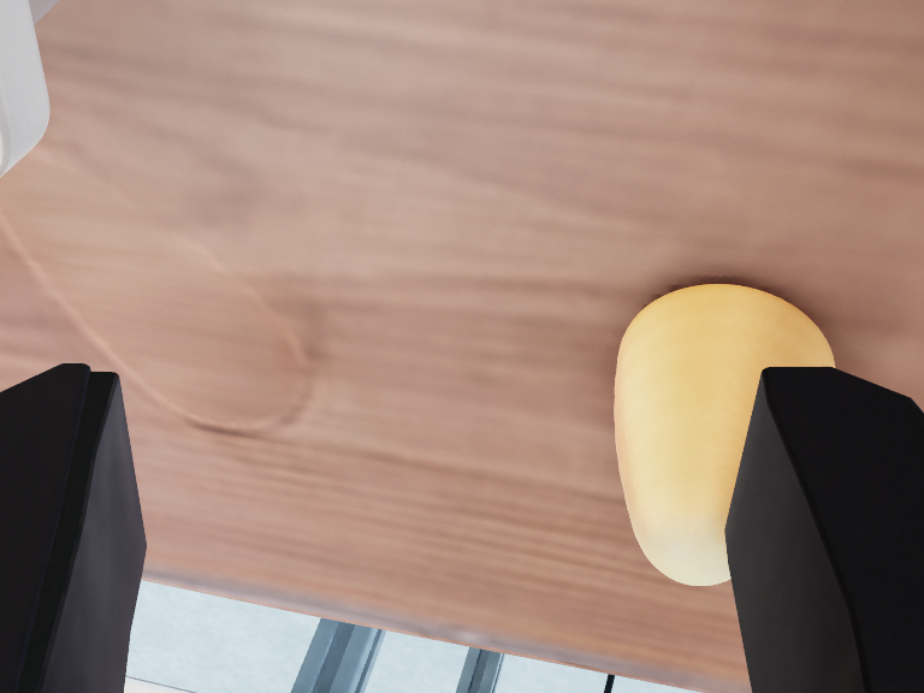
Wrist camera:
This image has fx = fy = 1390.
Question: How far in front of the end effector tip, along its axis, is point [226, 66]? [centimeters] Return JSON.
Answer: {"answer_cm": 10.9}

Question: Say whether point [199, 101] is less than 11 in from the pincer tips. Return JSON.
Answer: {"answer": true}

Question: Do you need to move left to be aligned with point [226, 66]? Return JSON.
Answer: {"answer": true}

